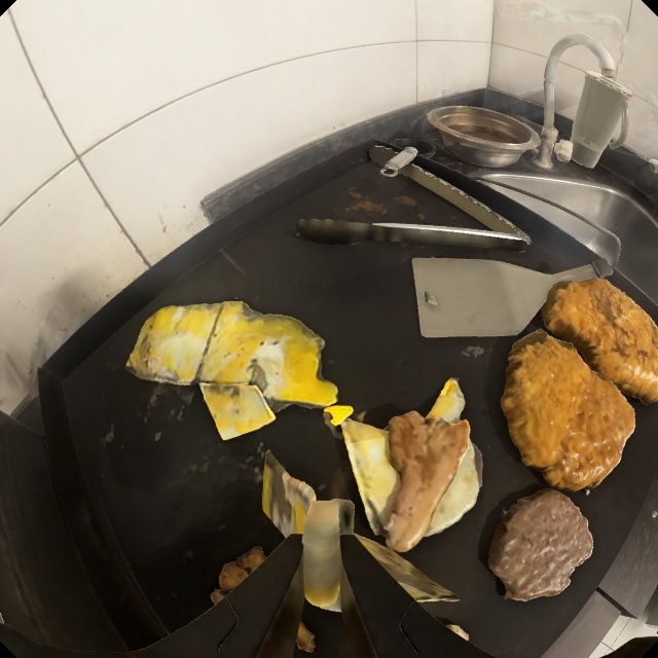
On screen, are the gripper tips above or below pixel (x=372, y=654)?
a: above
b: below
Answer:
a
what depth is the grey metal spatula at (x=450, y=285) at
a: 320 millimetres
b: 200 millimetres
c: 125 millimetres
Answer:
a
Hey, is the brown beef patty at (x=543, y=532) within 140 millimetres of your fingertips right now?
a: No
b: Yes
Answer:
a
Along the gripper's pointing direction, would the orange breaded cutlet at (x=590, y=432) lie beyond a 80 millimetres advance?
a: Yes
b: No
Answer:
a
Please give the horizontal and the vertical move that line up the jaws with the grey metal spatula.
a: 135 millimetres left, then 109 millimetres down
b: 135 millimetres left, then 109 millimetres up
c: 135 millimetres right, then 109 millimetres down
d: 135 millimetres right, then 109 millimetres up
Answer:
d
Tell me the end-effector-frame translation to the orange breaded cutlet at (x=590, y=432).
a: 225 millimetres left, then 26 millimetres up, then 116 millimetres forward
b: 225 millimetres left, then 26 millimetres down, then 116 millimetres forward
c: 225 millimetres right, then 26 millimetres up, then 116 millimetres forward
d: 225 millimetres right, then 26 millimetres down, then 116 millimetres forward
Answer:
d
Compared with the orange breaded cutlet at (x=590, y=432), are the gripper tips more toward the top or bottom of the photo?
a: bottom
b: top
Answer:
a
